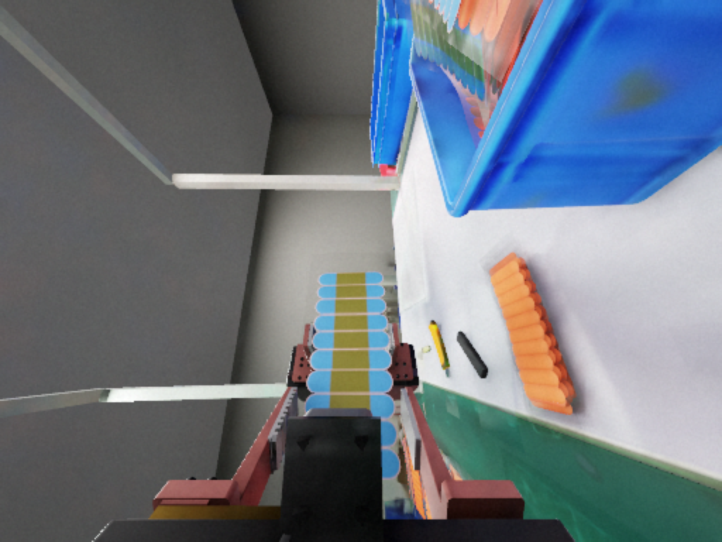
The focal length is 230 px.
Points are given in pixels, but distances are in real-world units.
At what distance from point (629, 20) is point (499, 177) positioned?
74mm

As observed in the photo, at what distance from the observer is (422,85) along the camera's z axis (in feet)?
0.940

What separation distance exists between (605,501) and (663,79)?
323 mm

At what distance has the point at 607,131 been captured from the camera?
0.426ft

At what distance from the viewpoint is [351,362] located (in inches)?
7.03

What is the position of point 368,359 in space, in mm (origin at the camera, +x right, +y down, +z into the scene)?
(6, 68, 180)

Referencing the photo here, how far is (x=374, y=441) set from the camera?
66 mm

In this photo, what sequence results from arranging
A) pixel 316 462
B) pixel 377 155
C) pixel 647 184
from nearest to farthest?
1. pixel 316 462
2. pixel 647 184
3. pixel 377 155

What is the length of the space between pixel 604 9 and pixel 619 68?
0.030 metres

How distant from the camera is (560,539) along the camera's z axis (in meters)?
0.067

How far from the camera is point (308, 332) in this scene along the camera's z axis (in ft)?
0.626

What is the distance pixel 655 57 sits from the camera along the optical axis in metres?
0.102

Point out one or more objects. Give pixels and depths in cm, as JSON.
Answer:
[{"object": "yellow utility knife", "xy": [439, 343], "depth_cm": 59.7}, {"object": "black utility knife", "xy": [473, 353], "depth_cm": 42.8}, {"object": "metal post", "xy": [147, 391], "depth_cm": 83.2}]

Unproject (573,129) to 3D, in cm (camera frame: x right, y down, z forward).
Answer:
(11.6, -7.8, 12.8)

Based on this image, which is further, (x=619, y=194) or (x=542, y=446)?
(x=542, y=446)

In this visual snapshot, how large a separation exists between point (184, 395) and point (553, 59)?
1.148 meters

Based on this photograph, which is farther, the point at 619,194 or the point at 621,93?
the point at 619,194

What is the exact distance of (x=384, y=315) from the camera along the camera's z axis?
203mm
